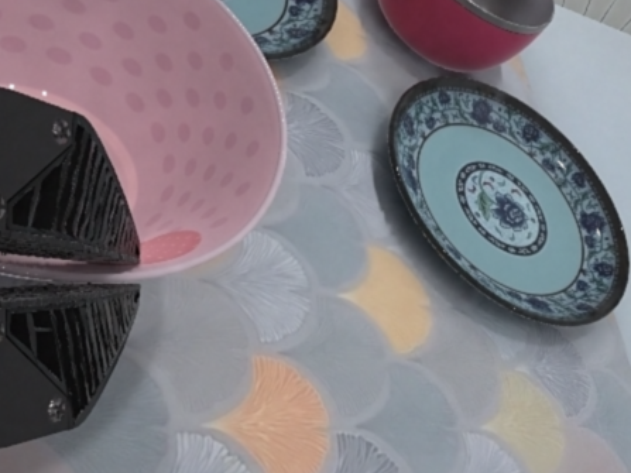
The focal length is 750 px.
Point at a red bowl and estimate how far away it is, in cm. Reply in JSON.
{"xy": [494, 9], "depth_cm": 54.6}
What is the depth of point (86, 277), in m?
0.172
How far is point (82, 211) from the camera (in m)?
0.152
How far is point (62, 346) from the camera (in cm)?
14.6
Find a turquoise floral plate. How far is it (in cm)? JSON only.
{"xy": [514, 187], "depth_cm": 48.3}
